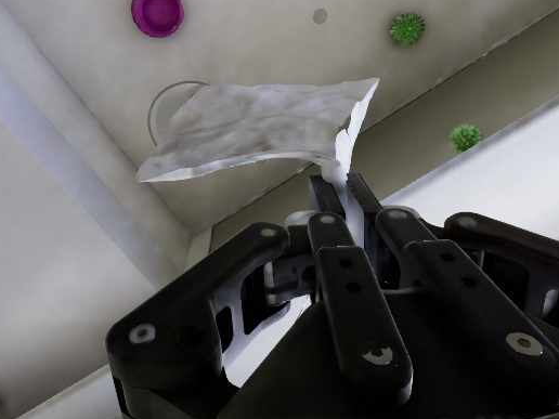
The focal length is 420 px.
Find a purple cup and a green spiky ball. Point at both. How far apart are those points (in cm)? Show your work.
Purple cup: pixel (165, 9), depth ≈ 50.7 cm
Green spiky ball: pixel (411, 35), depth ≈ 49.4 cm
Difference in the image plane ≈ 29.3 cm
Depth difference = 50.7 - 49.4 = 1.3 cm
Total distance = √(difference in the image plane² + depth difference²) = √(29.3² + 1.3²) = 29.3 cm
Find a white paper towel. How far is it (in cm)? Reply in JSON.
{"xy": [283, 125], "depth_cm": 21.5}
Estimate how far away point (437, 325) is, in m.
0.086
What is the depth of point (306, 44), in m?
0.528
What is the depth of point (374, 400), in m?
0.068
